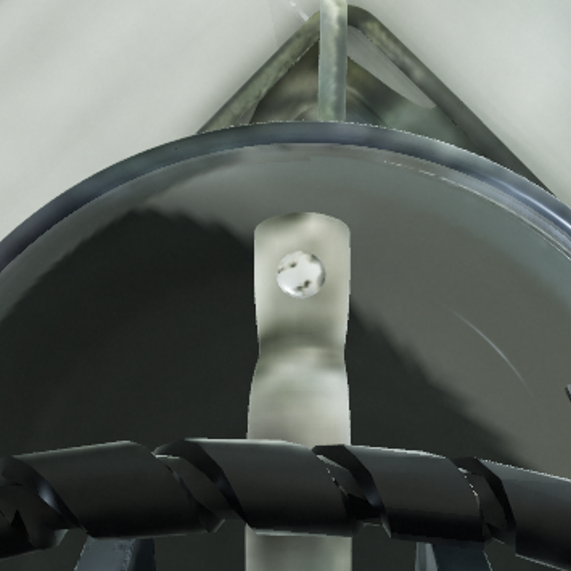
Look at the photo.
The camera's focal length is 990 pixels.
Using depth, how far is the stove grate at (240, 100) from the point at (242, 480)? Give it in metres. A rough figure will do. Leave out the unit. 0.23
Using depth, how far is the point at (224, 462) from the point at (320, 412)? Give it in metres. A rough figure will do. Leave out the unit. 0.04
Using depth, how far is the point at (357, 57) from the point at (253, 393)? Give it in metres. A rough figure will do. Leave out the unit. 0.20
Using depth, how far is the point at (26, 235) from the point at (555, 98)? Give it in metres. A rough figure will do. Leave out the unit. 0.20
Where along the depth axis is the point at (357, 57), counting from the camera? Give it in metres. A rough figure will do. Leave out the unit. 0.33
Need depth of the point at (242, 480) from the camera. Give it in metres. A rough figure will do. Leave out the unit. 0.10
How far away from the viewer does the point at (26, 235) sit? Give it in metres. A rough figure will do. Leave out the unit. 0.19
